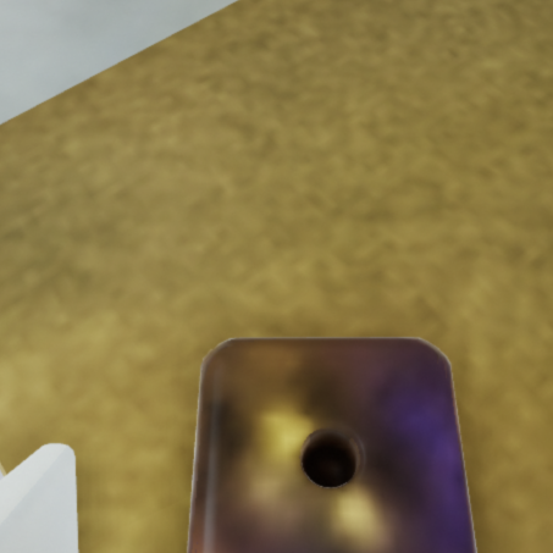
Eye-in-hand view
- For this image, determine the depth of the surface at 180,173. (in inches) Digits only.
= 6.4
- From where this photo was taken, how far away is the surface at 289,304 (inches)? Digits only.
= 5.7
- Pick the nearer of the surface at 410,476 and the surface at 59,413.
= surface at 410,476
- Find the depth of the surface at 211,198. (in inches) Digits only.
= 6.2
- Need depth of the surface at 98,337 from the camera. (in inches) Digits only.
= 5.6
